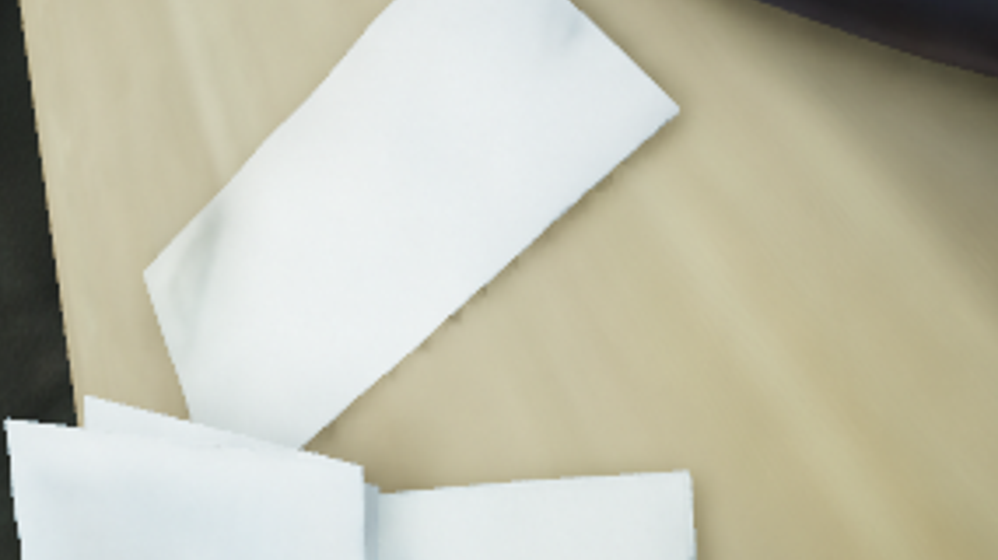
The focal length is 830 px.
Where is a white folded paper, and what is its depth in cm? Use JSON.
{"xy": [449, 141], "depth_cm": 27.6}
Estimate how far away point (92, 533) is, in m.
0.244
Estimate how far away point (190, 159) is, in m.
0.351
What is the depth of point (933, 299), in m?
0.199
